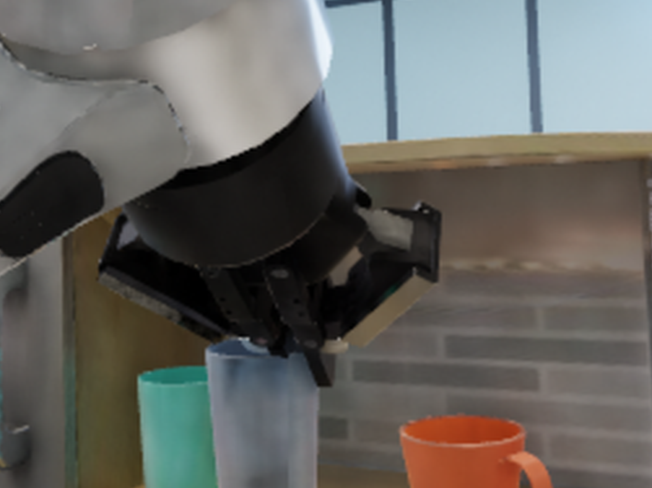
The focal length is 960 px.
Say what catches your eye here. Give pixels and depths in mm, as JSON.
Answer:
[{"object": "blue cup", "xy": [253, 395], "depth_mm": 394}, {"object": "orange cup", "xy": [442, 468], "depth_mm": 436}]

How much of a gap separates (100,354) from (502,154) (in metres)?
0.244

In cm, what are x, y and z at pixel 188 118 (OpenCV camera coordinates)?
(-3.4, -3.2, 23.6)

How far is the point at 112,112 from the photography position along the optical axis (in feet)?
0.737

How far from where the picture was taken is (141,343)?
53.7 cm

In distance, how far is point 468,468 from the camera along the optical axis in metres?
0.433

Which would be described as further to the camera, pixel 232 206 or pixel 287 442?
pixel 287 442

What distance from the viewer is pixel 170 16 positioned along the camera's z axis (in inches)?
8.35

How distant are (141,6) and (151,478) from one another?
1.072 feet

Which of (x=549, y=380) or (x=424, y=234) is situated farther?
(x=549, y=380)

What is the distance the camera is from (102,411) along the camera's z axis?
508 mm

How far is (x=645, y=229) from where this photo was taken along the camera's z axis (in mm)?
465

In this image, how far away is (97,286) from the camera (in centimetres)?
50.3

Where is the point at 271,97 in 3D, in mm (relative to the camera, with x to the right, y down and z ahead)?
(-14, -38, 245)

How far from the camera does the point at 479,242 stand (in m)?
0.521

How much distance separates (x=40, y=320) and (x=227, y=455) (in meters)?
0.141

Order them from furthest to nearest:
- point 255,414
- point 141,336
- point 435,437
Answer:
point 141,336, point 435,437, point 255,414

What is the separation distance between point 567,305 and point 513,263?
35 mm
